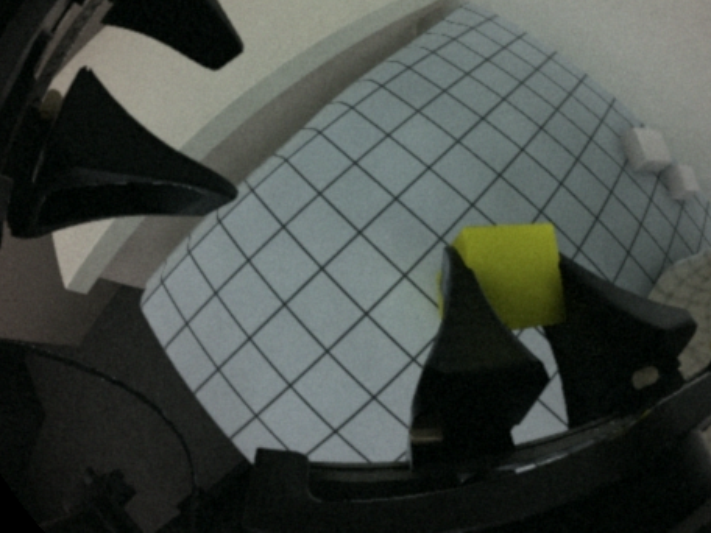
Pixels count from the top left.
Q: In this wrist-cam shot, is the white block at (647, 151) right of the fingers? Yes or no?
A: yes
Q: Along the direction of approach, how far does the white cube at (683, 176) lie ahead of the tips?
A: 10.9 centimeters
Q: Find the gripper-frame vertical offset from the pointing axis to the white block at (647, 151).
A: 2.7 centimeters up
